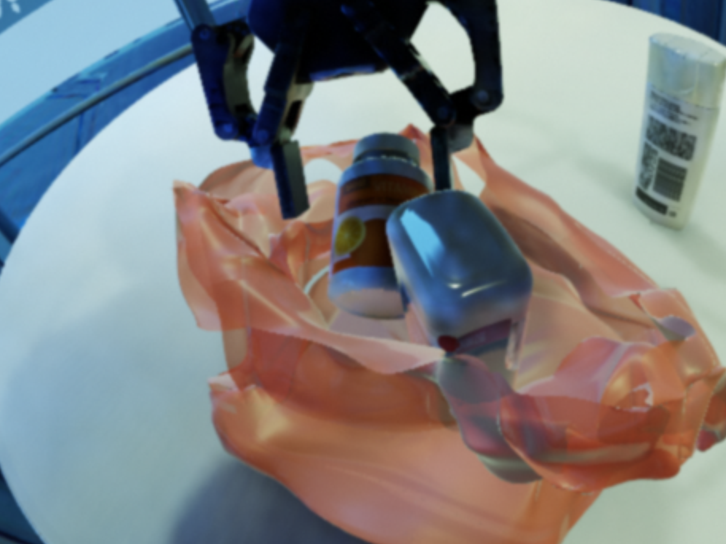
Q: Please determine how far apart the white bottle at (663, 190) and point (561, 147) are. Tell me briefly.
A: Somewhere around 10.9 centimeters.
Q: Depth estimate for point (329, 170), please. Answer in a sentence.
A: I'd say 39.8 centimeters.
Q: Which is closer: point (129, 514), the white bottle at (663, 190)? Answer in a sentence.
A: Point (129, 514) is nearer.
Q: I need the actual distance from point (129, 514) to point (378, 15), not the on-screen one. Tell me briefly.
A: Straight line: 27.1 centimeters.
Q: How much farther from the camera is point (326, 132) than point (505, 158)? Tell me briefly.
A: Just about 8.1 centimeters.
Q: Point (561, 147): more than 80 centimeters from the lens or not?
A: nope
Q: What distance separates point (310, 72) from the camera? Tell me briefly.
A: Close to 20.8 centimeters.
Q: Taking depth into account, what's the distance between point (329, 170) and point (505, 158)? Answer in a sentence.
A: My estimate is 14.2 centimeters.
